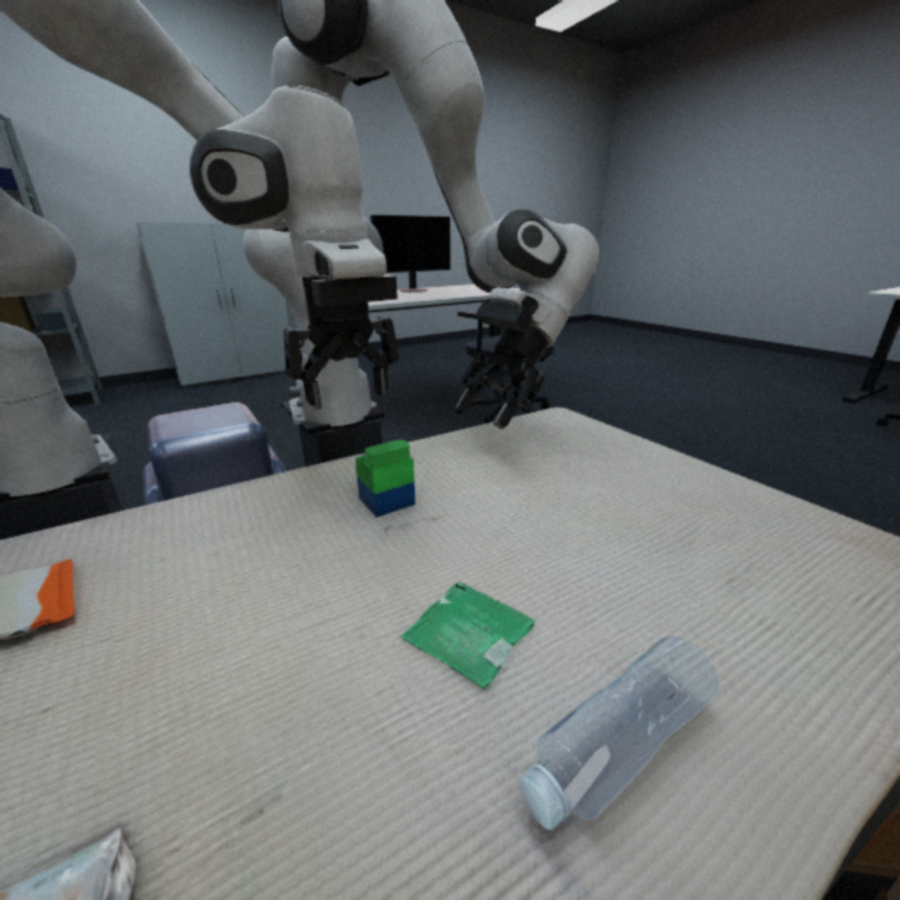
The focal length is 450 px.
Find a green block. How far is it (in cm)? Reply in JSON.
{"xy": [388, 464], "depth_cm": 61.5}
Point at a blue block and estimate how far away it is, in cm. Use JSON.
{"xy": [381, 505], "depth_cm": 63.1}
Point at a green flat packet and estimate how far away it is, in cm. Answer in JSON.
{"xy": [478, 629], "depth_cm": 44.4}
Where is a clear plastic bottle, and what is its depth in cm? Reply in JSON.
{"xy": [605, 747], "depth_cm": 29.6}
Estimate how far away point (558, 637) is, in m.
0.440
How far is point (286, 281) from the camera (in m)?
0.812
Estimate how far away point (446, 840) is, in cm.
29.3
